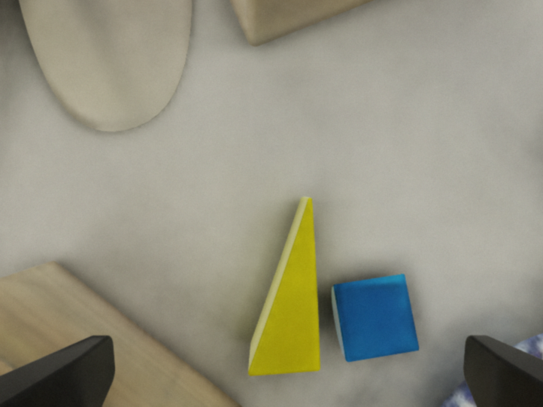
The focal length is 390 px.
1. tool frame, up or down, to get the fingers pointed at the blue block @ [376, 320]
For pointing at the blue block @ [376, 320], the required vertical shift in the end effector's frame is down.
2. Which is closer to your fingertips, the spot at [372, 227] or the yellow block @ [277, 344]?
When the spot at [372, 227] and the yellow block @ [277, 344] are compared by distance to the fingertips, the closer is the yellow block @ [277, 344].
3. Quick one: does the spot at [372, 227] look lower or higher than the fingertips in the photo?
In the photo, the spot at [372, 227] appears higher than the fingertips.
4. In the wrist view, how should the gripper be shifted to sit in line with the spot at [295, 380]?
To face the spot at [295, 380] head-on, the hand should translate 0.002 meters to the right and 0.052 meters down.
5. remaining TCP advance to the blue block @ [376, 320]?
The approach-axis offset between the TCP and the blue block @ [376, 320] is 0.059 meters.
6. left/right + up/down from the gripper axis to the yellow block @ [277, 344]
In the gripper's own frame, pointing the fingers straight at the yellow block @ [277, 344] calls for a shift of 0.004 meters to the left and 0.021 meters down.
